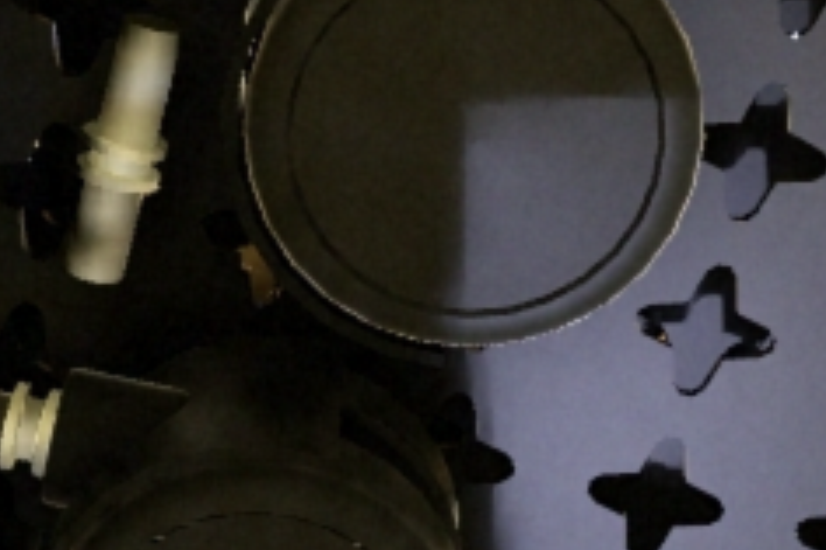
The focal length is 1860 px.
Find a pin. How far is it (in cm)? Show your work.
Location: (106, 218)
Edge pixels: (90, 279), (156, 14)
Size in the image = √((156 - 90)² + (279 - 14)²) = 273 px
Physical size ≈ 3.0 cm
Depth = focal length × physical size / size in the image = 1860 × 3.0 / 273 = 20.4 cm
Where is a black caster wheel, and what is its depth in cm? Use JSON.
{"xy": [292, 523], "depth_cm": 18.6}
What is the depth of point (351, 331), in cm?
18.1
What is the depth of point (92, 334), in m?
0.215
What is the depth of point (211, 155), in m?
0.209
